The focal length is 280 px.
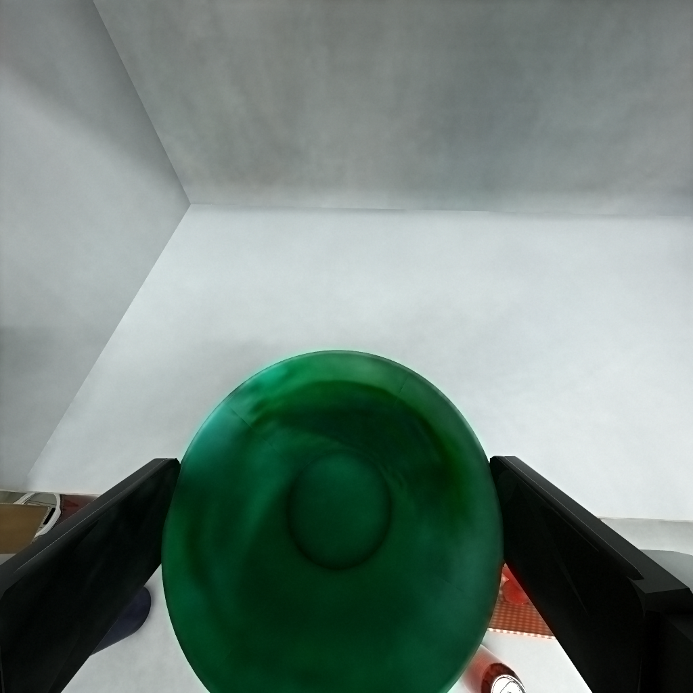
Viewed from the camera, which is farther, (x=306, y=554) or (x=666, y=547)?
(x=666, y=547)

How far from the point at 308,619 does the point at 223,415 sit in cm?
6.6

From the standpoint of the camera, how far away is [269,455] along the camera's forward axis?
112 millimetres

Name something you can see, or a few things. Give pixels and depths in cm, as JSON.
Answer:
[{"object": "green cup", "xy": [374, 487], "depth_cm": 13.7}]

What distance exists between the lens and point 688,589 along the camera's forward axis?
0.112 ft

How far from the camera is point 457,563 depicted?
7.3cm

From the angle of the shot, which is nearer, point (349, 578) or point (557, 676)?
point (349, 578)

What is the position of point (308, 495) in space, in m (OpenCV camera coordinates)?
(-0.019, 0.072, 0.135)

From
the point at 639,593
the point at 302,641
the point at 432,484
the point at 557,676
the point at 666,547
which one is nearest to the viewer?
the point at 639,593

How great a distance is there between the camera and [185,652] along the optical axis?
53mm

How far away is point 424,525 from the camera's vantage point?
3.88 inches

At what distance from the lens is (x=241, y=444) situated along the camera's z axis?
0.09m

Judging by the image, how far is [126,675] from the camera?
47.7 centimetres

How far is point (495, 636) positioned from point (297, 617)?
676 mm

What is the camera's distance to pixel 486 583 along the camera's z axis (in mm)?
61

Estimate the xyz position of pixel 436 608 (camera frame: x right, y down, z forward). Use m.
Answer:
(0.022, 0.065, 0.069)

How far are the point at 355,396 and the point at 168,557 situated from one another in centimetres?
6.8

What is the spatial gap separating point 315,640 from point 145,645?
2.342 ft
